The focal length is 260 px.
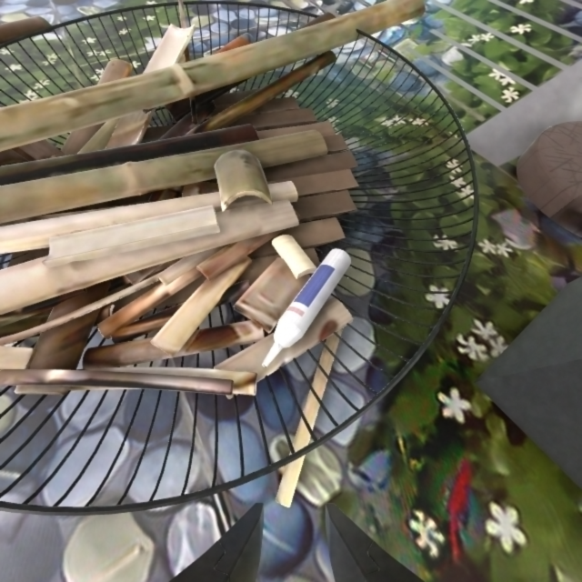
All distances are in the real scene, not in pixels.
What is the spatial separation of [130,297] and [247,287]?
0.085 meters

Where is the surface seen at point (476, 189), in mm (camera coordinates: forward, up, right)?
(190, 74, 135)

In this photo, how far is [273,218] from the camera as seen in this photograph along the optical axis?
0.654 ft

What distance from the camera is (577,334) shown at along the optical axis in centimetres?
14.3

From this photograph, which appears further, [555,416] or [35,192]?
[35,192]

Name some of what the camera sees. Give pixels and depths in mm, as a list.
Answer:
- black wire basket [12,509]: 106 mm
- wide bamboo stub [239,165]: 200 mm
- wide green bamboo strip [89,193]: 197 mm

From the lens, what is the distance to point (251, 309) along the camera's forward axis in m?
0.170

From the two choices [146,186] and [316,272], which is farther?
[146,186]

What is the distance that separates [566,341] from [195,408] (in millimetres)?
211

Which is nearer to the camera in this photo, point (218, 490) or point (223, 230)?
point (218, 490)

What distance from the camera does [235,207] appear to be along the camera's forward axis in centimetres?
20.1

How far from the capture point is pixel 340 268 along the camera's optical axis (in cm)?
18.2

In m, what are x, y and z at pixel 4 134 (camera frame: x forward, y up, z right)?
(0.200, 0.120, -0.220)

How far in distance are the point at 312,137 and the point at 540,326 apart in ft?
0.816

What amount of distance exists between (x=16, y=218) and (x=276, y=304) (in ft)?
0.641

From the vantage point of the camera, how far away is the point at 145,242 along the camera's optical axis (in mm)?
172

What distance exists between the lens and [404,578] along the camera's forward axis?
0.242 feet

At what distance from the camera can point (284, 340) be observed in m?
0.153
